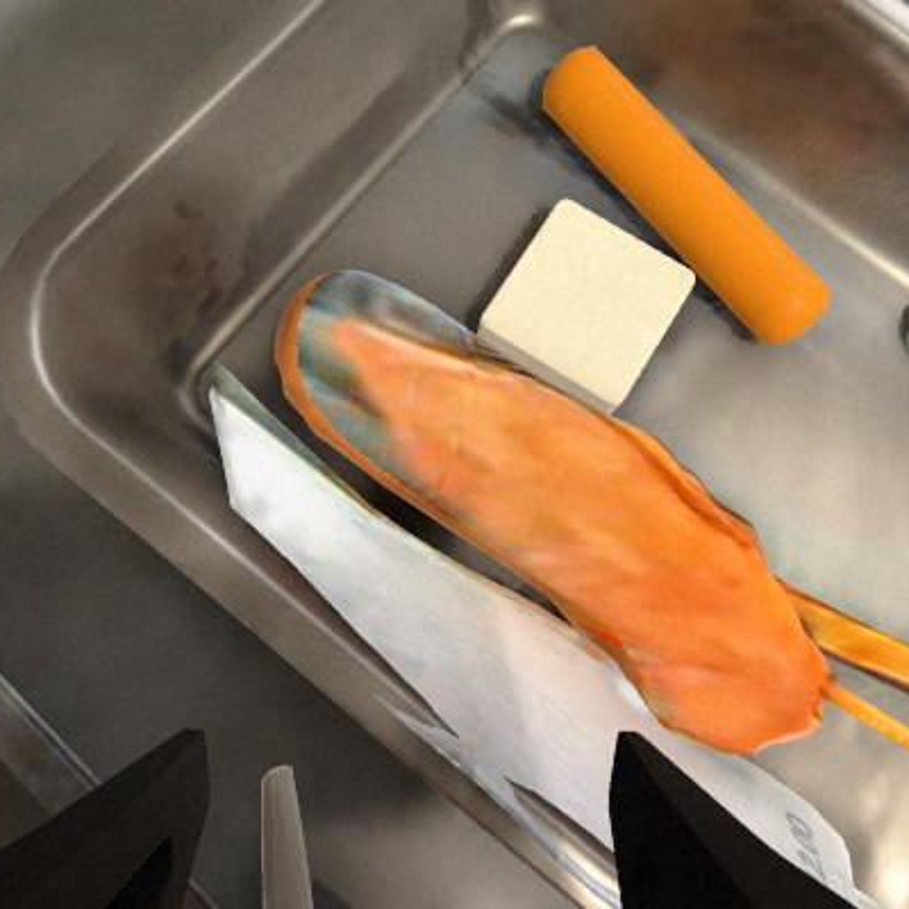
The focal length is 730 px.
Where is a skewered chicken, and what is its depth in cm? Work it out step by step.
Position in the image: (444, 430)
Edge pixels: (287, 304), (824, 705)
Size in the image = √((824 − 287)² + (705 − 304)²) = 670 px
True size ≈ 15.5 cm
Depth = focal length × true size / size in the image = 730 × 15.5 / 670 = 16.9 cm
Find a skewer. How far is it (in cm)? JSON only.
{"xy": [828, 689], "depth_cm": 15.7}
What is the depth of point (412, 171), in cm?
20.8
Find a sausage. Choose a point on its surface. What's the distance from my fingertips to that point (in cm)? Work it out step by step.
Where the fingertips would meet: pixel (409, 762), depth ≈ 11.0 cm
Sausage: pixel (657, 157), depth ≈ 18.8 cm
Forward = object depth − fingertip depth = 18.8 − 11.0 = 7.8 cm
Right of the fingertips ≈ 6.1 cm
Down from the fingertips ≈ -12.3 cm
Straight-line distance = √(forward² + right² + down²) = √(7.8² + 6.1² + (-12.3)²) = 15.8 cm
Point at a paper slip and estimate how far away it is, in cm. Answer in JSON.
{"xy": [428, 626], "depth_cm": 15.2}
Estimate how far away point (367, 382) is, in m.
0.179
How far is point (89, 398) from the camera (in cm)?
15.0
